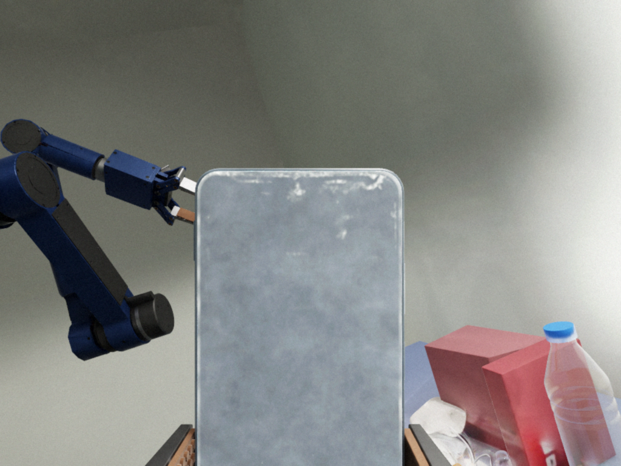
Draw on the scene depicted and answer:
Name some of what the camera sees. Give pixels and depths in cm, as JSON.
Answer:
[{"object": "smartphone", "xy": [281, 249], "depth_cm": 14.4}]

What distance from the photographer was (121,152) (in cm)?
68.2

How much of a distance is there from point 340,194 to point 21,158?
0.56 meters

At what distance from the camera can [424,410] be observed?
2.204ft

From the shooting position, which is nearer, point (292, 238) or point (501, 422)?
point (292, 238)

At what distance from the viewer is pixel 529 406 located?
19.69 inches

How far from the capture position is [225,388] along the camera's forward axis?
14.3 cm

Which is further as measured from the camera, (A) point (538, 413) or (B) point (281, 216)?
(A) point (538, 413)

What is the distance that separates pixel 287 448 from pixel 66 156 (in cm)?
68.9

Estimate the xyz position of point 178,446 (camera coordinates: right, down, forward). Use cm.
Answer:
(-4.5, 7.2, 13.5)

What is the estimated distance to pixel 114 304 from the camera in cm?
64.4

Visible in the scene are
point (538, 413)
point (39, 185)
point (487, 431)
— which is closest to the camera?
point (538, 413)

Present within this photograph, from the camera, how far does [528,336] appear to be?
1.978 feet

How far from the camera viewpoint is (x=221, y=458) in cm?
14.3

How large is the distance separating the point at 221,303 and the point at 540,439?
53.2cm

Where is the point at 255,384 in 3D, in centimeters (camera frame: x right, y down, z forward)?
(-2.0, 5.5, 14.3)

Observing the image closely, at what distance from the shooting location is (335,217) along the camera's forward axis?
144 millimetres

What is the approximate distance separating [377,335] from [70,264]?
1.939ft
